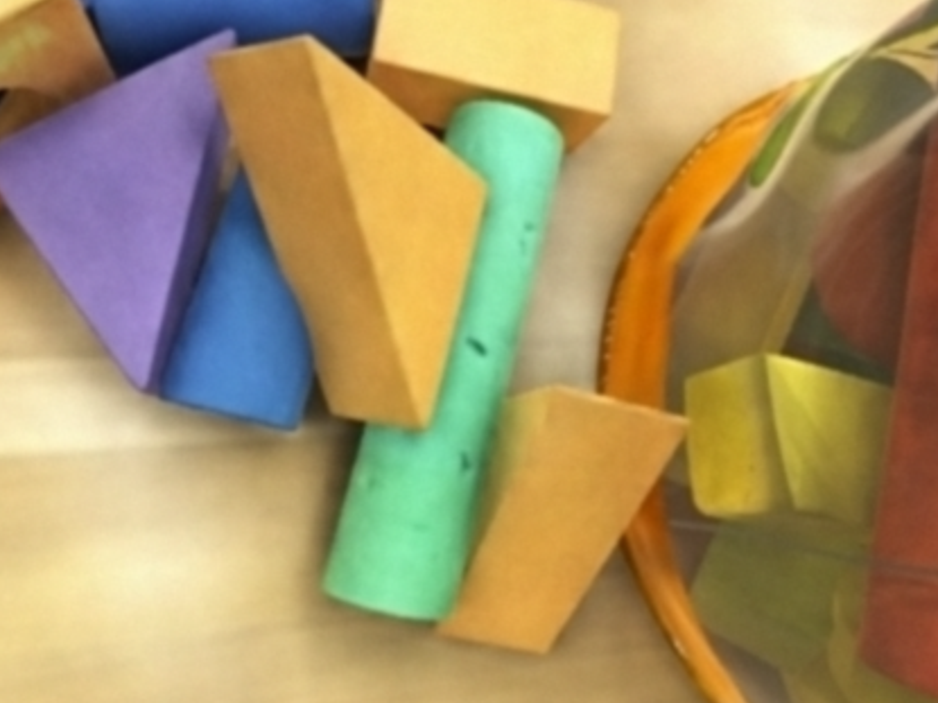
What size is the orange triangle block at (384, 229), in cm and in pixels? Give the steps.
True size ≈ 9.3 cm
Opposite edges: (317, 41), (440, 386)
Size in the image = √((440 - 317)² + (386 - 41)²) = 366 px
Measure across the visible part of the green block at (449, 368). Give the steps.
True size ≈ 15.0 cm
Opposite edges: (383, 612), (521, 108)
Size in the image = √((521 - 383)² + (612 - 108)²) = 523 px
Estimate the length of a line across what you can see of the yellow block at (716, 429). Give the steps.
True size ≈ 3.7 cm
Opposite edges: (710, 371), (725, 508)
Size in the image = √((725 - 710)² + (508 - 371)²) = 138 px
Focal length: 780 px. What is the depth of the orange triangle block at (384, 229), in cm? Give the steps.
Distance = focal length × true size / size in the image = 780 × 9.3 / 366 = 19.8 cm
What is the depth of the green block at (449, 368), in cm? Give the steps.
Distance = focal length × true size / size in the image = 780 × 15.0 / 523 = 22.4 cm
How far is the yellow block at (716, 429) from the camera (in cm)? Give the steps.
Distance = focal length × true size / size in the image = 780 × 3.7 / 138 = 20.9 cm
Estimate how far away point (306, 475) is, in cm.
24.3
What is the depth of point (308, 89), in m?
0.177
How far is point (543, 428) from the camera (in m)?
0.198
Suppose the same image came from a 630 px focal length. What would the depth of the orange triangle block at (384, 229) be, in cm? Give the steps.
Distance = focal length × true size / size in the image = 630 × 9.3 / 366 = 16.0 cm
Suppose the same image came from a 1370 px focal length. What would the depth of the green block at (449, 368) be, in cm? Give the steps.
Distance = focal length × true size / size in the image = 1370 × 15.0 / 523 = 39.3 cm
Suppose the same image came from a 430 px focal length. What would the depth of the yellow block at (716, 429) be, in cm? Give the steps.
Distance = focal length × true size / size in the image = 430 × 3.7 / 138 = 11.5 cm
